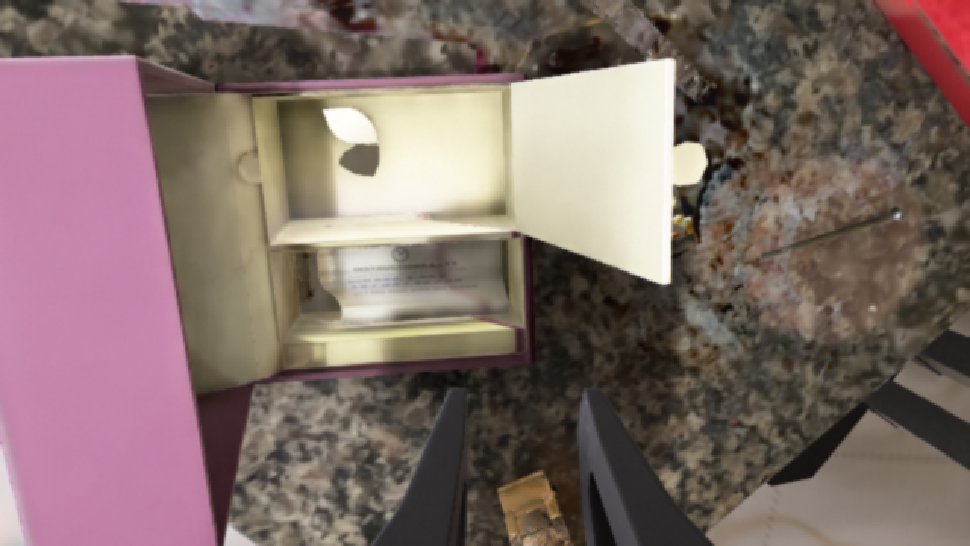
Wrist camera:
Seen from the wrist camera, point x=212, y=153 is offset from the fingertips by 10 cm left.
From the fingertips, the distance to point x=628, y=97 comes to 8 cm.
The arm's lateral step to align the jaws with point x=764, y=291 is 13 cm right.
In the pointing direction, the distance still to close between the jaws and point x=764, y=291 is 15 cm.
